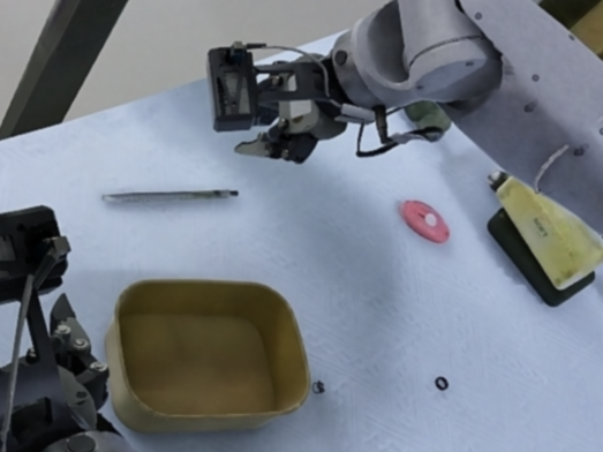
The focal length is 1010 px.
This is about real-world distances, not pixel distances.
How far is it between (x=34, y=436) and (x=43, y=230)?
0.090 metres

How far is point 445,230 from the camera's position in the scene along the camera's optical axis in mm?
1096

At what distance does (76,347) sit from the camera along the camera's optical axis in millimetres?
543

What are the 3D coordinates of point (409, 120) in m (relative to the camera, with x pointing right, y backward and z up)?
(0.124, -1.174, 0.122)

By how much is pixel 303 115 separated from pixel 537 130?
21.0 centimetres

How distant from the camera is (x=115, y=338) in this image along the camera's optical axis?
811 millimetres

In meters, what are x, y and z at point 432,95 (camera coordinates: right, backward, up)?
(0.102, -0.801, 0.103)

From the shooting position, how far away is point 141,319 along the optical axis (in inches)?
34.41

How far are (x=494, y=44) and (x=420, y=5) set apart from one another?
0.069m

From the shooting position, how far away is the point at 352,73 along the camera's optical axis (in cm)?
82.6

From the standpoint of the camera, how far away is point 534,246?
1.100 metres

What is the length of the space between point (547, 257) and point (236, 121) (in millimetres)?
433

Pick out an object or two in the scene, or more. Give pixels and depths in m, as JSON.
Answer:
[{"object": "pink oval disc", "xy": [432, 224], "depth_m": 1.091}, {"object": "pen", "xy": [164, 197], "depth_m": 0.948}, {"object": "mustard-yellow container", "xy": [163, 366], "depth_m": 0.862}]

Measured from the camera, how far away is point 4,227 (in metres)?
0.434

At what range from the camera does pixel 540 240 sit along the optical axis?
1091mm
